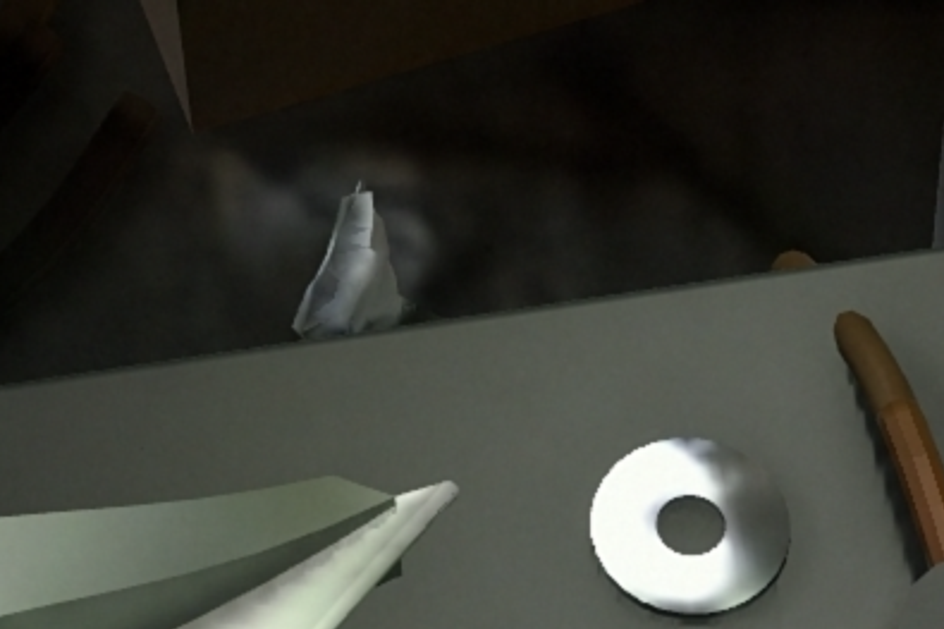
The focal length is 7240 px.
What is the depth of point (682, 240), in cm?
168.0
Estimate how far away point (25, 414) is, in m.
0.812
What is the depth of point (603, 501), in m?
0.809
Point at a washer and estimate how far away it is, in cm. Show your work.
Pixel: (744, 479)
Edge pixels: (590, 528), (791, 528)
Size in pixels = 791 - 590 = 201 px
Real size ≈ 2.2 cm
Depth = focal length * real size / size in pixels = 7240 * 2.2 / 201 = 79.2 cm
